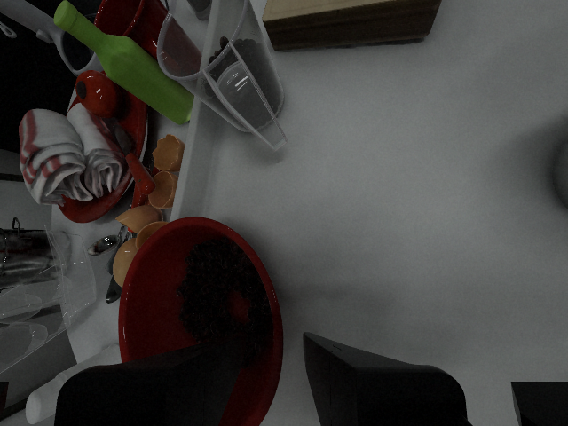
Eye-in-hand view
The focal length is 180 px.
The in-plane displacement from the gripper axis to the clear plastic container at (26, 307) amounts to 37 cm left and 4 cm down.
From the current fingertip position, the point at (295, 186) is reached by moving 2 cm right, 11 cm up and 5 cm forward.
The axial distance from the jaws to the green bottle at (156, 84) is 6 cm.
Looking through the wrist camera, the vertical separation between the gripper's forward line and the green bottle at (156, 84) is 23 cm up.
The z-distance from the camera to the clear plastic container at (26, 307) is 27 cm.
